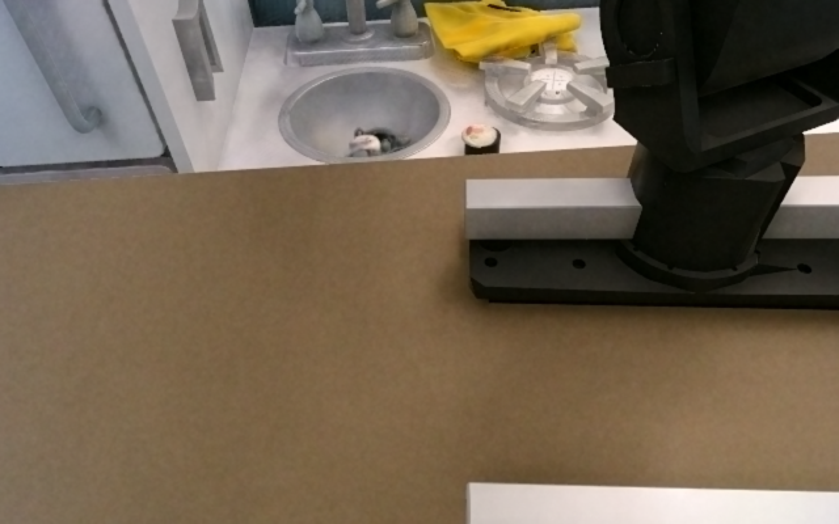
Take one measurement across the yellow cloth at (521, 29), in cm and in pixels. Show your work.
Real size ≈ 14.2 cm
Opposite edges: (436, 34), (579, 27)
Size in the image = √((579 - 436)² + (34 - 27)²) = 143 px
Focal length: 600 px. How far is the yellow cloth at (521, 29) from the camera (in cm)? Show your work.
Depth = focal length × real size / size in the image = 600 × 14.2 / 143 = 59.6 cm
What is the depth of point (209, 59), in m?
0.473
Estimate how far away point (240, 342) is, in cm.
26.8
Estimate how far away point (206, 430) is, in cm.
24.0
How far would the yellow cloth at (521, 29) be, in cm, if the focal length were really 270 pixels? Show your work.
Depth = focal length × real size / size in the image = 270 × 14.2 / 143 = 26.8 cm
